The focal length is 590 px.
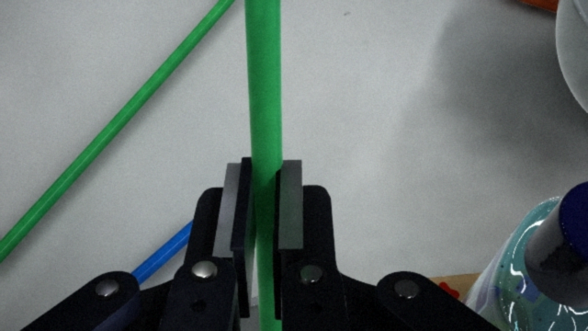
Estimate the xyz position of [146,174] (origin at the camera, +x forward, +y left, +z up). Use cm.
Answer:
(33.8, 8.4, -0.5)

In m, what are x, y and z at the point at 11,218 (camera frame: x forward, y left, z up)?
(0.326, 0.156, -0.029)

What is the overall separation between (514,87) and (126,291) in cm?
31.2

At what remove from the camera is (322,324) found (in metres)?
0.107

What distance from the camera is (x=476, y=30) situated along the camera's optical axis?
0.389 meters

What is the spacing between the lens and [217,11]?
39.0 cm

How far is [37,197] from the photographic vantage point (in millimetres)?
332

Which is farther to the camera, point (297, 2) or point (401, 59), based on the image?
point (297, 2)

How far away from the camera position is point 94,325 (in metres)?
0.105

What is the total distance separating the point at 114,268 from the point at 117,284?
0.209 m

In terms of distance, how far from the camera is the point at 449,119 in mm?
354

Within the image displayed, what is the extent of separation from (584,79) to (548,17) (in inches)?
4.32

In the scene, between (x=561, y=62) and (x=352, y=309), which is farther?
(x=561, y=62)

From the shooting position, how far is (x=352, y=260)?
0.311 m

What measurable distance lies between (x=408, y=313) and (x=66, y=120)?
30.1 centimetres

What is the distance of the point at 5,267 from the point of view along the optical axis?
0.312 metres

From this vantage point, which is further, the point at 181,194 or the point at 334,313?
the point at 181,194
